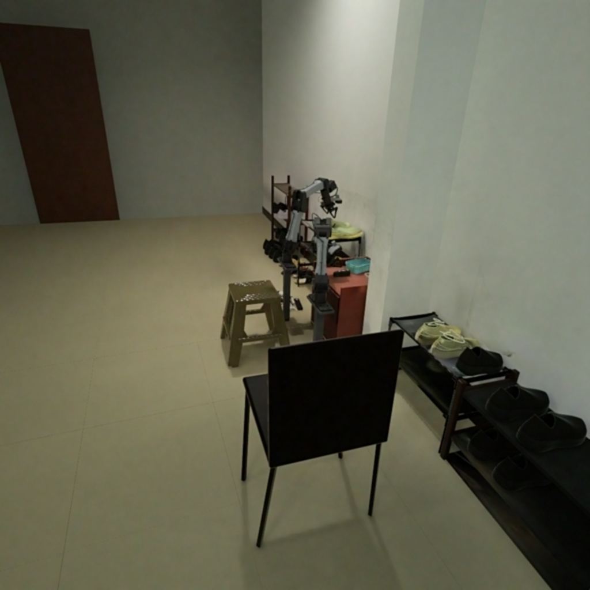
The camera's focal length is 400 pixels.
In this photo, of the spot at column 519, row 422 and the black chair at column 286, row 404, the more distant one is the spot at column 519, row 422.
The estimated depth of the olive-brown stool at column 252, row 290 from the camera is 2.35 m.
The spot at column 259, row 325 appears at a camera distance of 2.76 m.
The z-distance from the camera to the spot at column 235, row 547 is 1.37 m.
